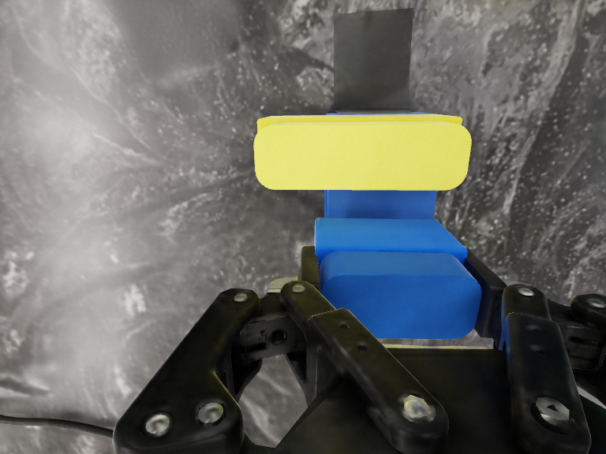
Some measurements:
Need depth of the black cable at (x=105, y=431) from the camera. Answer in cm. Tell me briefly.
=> Maybe 33.5 cm.
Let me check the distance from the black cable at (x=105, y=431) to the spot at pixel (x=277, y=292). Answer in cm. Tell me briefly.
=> Best guess: 32.4 cm.
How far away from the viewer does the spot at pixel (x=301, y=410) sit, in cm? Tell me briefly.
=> Its depth is about 32.6 cm.
